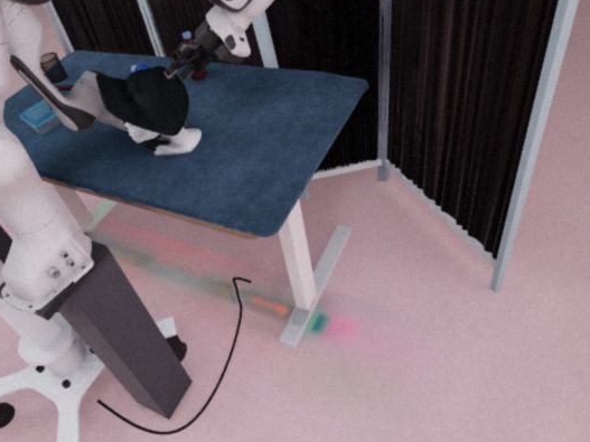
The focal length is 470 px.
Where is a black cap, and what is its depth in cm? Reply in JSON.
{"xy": [164, 95], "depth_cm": 117.0}
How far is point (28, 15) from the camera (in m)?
1.173
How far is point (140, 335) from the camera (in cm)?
131.8
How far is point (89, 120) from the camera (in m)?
1.296
